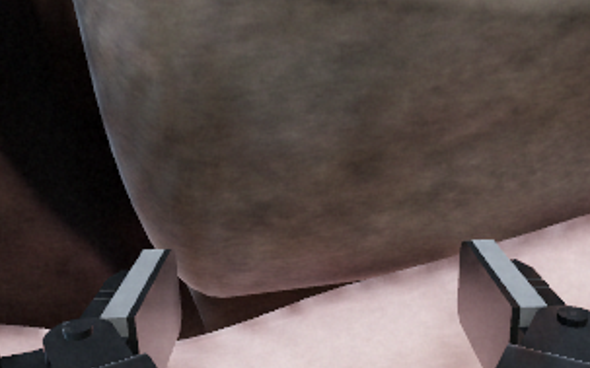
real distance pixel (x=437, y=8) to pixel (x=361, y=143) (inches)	1.5
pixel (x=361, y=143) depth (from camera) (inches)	6.2
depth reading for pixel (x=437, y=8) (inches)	5.3
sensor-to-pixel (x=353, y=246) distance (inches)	7.7
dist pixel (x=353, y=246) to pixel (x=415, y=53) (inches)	2.9
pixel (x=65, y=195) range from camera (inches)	7.9
